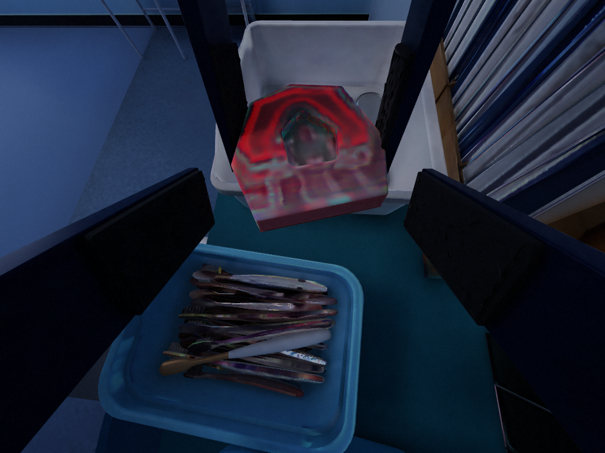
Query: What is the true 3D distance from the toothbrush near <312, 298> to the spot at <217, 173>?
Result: about 20.0cm
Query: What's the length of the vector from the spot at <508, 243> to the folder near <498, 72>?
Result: about 29.5cm
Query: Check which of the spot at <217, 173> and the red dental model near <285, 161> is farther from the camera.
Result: the spot at <217, 173>
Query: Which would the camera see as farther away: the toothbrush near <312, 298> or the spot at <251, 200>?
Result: the toothbrush near <312, 298>
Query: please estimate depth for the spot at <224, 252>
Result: about 21.9cm
